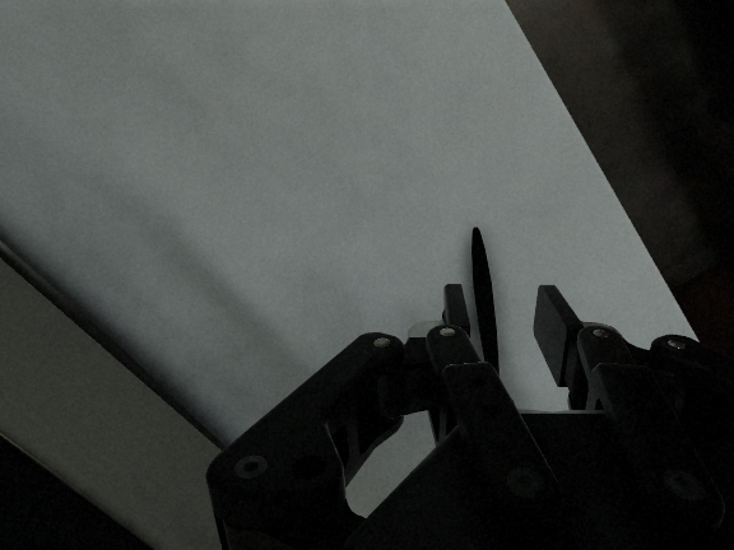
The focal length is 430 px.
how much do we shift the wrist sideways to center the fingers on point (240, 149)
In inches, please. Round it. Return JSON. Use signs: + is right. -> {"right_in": -5}
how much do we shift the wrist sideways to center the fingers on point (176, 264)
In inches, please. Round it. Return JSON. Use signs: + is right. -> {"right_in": -6}
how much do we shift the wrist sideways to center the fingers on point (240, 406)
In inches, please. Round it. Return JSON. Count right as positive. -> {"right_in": -6}
